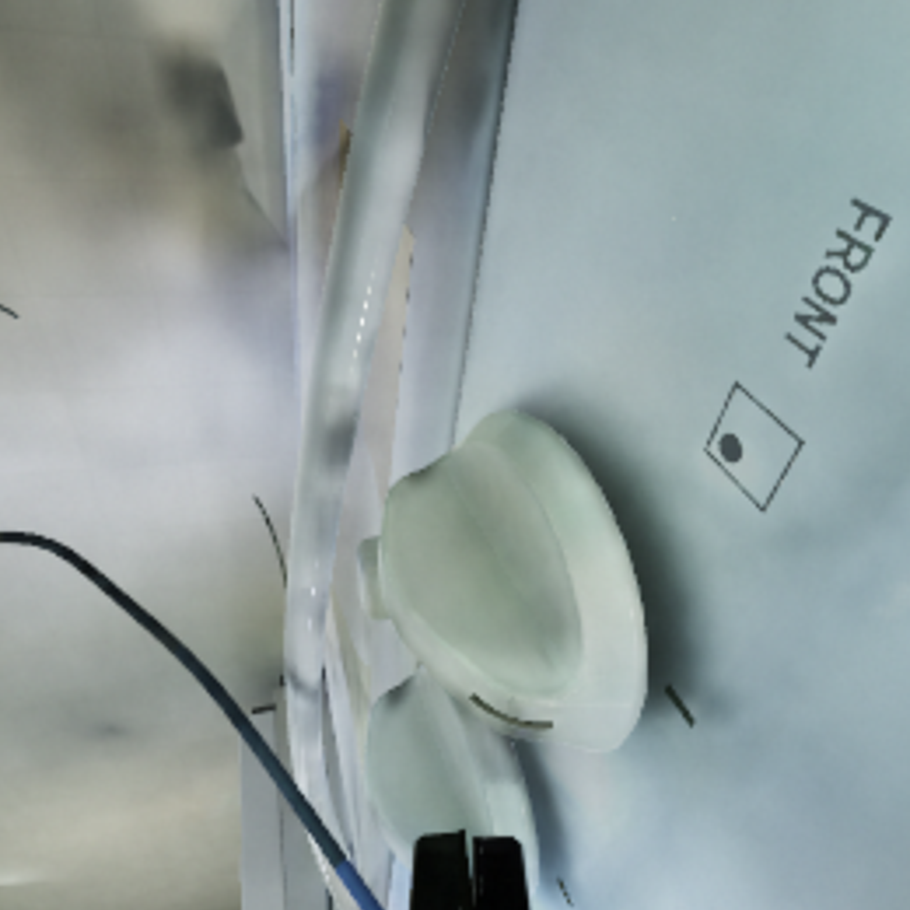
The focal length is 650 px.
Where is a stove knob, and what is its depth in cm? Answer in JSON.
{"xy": [516, 530], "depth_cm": 9.9}
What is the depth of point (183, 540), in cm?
121.0
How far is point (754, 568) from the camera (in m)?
0.075
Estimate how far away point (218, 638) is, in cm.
141.4
